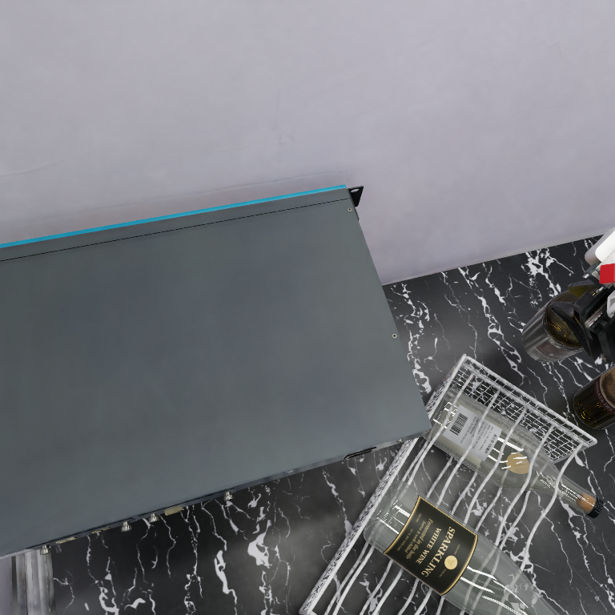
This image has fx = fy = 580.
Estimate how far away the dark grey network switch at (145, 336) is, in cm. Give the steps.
True span ~ 29.3 cm
Endpoints: (122, 223), (182, 510)
Span in the image = sqrt((182 - 122)**2 + (510 - 223)**2) = 293 px
Distance from the camera = focal length * true span / span in the image = 580 * 29.3 / 293 = 58.0 cm
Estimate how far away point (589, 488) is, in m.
0.859
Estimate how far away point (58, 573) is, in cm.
72.5
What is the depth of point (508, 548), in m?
0.804
